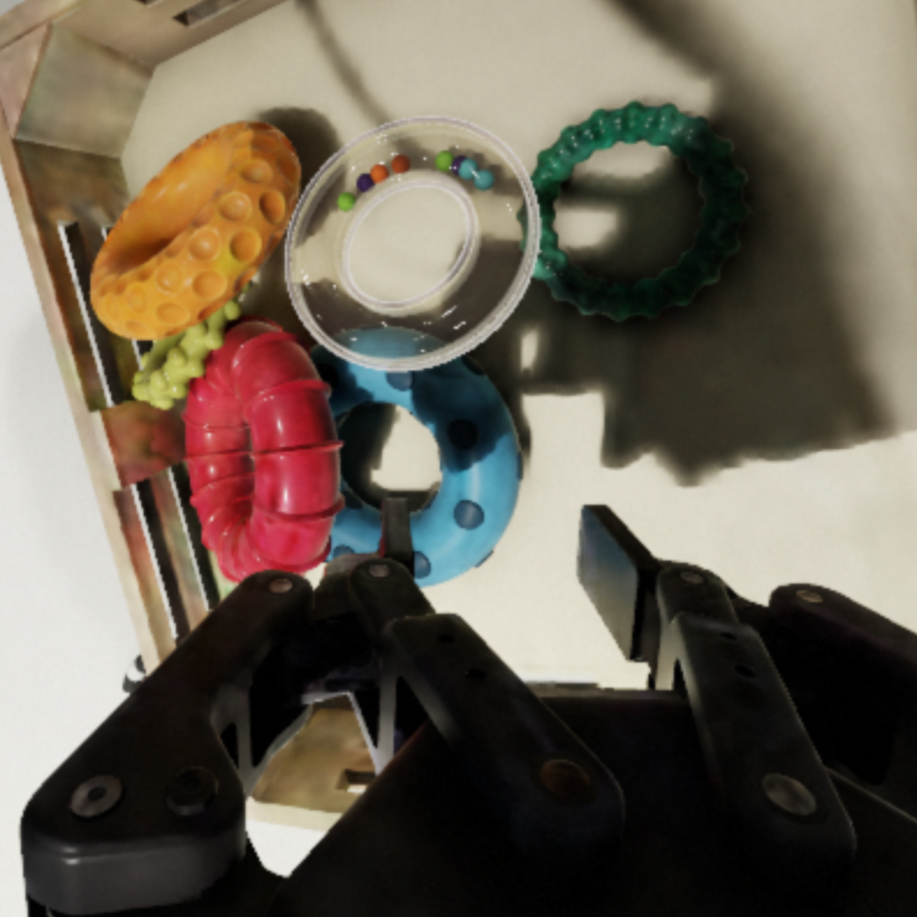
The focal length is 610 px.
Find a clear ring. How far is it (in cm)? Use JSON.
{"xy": [332, 193], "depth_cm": 19.8}
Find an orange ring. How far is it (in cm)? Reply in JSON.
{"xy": [179, 239], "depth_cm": 18.0}
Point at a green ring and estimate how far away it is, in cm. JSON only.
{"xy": [721, 191], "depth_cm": 17.1}
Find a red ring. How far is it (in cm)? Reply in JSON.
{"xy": [258, 385], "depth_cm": 18.6}
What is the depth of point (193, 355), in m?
0.200
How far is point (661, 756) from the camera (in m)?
0.078
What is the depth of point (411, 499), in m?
0.236
